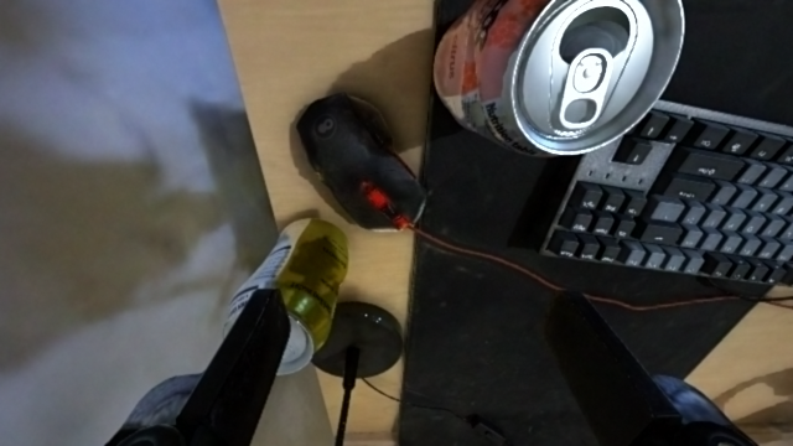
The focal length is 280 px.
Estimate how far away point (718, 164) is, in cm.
20.3
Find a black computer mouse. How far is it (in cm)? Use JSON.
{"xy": [333, 146], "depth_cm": 18.5}
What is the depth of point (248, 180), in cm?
83.2
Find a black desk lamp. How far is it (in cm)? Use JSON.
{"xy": [366, 336], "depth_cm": 30.6}
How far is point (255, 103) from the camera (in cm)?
20.6
